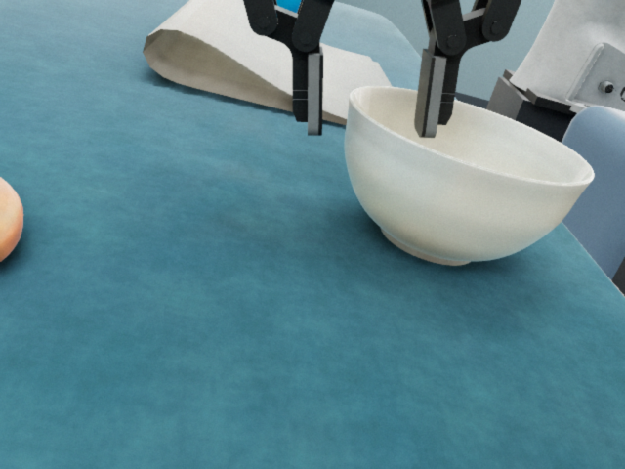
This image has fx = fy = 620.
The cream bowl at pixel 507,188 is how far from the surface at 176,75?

294 millimetres

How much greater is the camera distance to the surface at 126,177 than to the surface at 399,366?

77 millimetres

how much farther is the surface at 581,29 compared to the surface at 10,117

456 millimetres

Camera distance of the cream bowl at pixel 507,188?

244 millimetres

